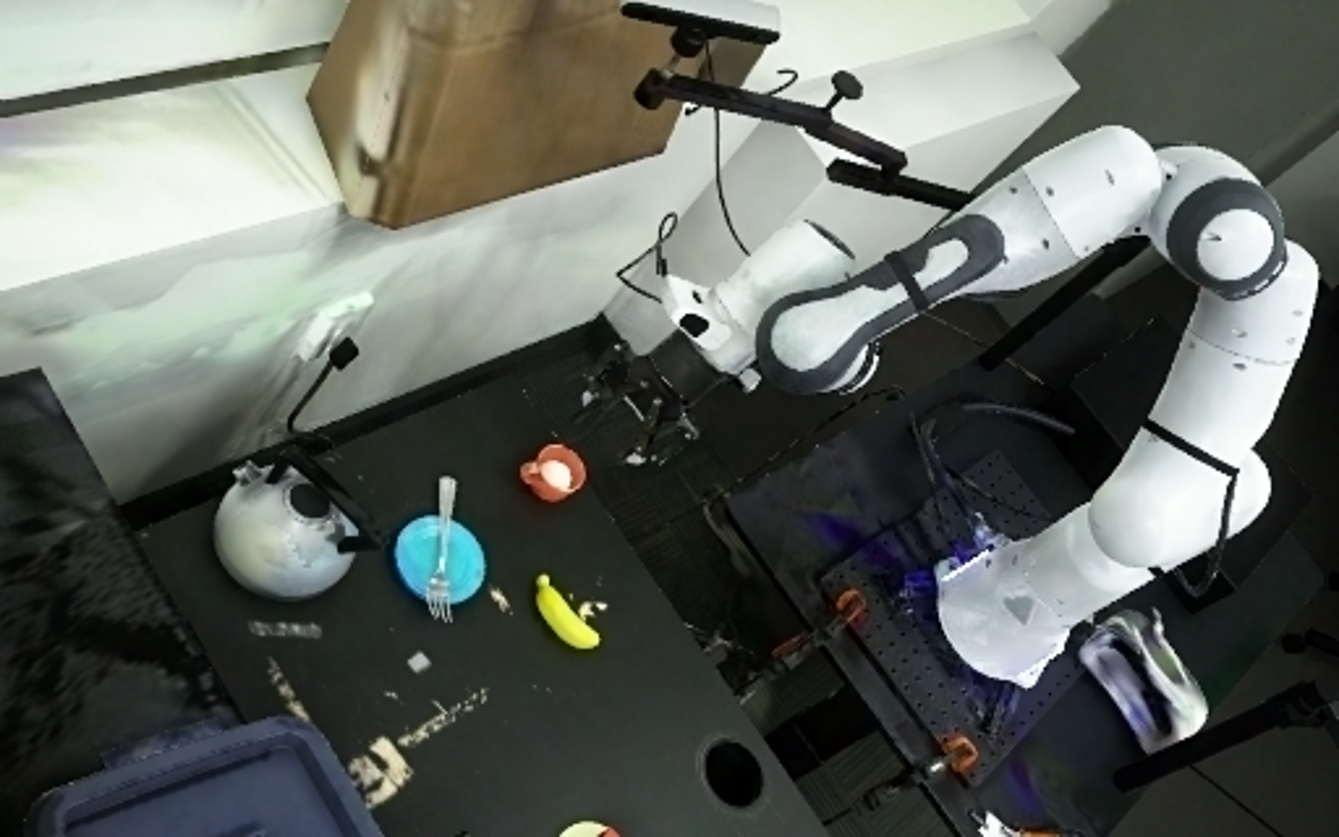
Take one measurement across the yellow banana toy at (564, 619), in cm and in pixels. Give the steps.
Real size ≈ 8.2 cm
Opposite edges: (539, 591), (590, 648)
Size in pixels = √((590 - 539)² + (648 - 591)²) = 76 px
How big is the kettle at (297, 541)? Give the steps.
Real size ≈ 14.6 cm
Opposite edges: (232, 471), (336, 583)
Size in pixels = √((336 - 232)² + (583 - 471)²) = 153 px
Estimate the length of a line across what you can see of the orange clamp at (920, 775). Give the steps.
Real size ≈ 16.2 cm
Opposite edges: (855, 814), (972, 745)
Size in pixels = √((972 - 855)² + (814 - 745)²) = 136 px
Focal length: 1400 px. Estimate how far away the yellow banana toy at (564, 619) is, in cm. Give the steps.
Distance = focal length × real size / size in pixels = 1400 × 8.2 / 76 = 151.1 cm
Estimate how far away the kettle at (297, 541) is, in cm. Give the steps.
Distance = focal length × real size / size in pixels = 1400 × 14.6 / 153 = 133.6 cm
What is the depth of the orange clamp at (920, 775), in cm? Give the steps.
Distance = focal length × real size / size in pixels = 1400 × 16.2 / 136 = 166.8 cm
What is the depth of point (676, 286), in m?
1.461
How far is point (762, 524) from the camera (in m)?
1.722
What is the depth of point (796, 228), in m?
1.447
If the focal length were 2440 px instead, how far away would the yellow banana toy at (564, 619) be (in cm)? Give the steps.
Distance = focal length × real size / size in pixels = 2440 × 8.2 / 76 = 263.3 cm
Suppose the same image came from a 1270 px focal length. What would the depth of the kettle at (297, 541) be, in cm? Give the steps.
Distance = focal length × real size / size in pixels = 1270 × 14.6 / 153 = 121.2 cm
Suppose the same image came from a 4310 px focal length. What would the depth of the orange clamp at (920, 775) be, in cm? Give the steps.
Distance = focal length × real size / size in pixels = 4310 × 16.2 / 136 = 513.4 cm
